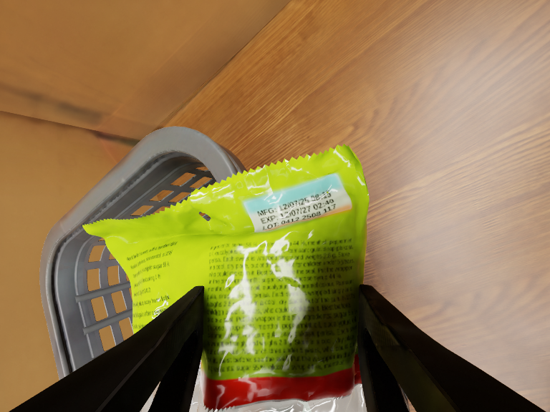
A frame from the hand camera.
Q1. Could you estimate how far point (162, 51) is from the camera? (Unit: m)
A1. 0.430 m

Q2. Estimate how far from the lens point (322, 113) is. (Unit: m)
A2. 0.423 m

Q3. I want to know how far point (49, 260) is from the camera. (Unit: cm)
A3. 28.5 cm

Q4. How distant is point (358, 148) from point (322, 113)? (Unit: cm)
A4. 8.5 cm

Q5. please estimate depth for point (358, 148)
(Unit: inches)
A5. 15.6 in

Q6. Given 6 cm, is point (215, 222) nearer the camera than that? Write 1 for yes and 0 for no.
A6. 0

